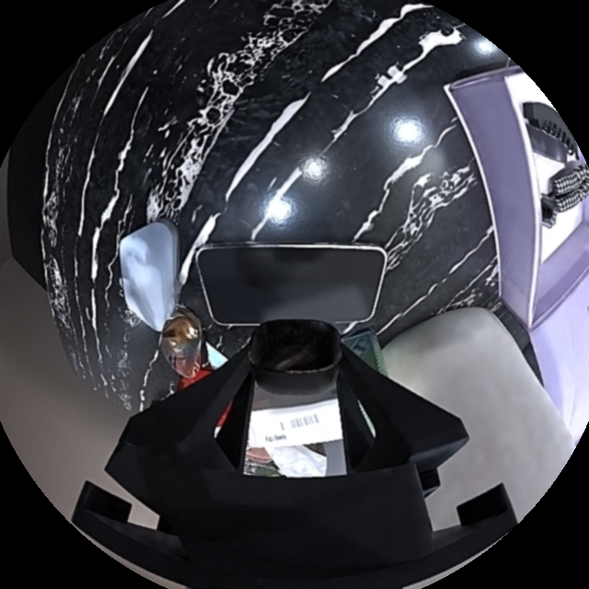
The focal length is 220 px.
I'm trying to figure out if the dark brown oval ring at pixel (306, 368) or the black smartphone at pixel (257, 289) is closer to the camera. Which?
The dark brown oval ring
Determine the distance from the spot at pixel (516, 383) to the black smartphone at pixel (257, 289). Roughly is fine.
Approximately 0.22m
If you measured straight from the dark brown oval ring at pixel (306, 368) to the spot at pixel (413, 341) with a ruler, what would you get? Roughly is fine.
Approximately 0.13m
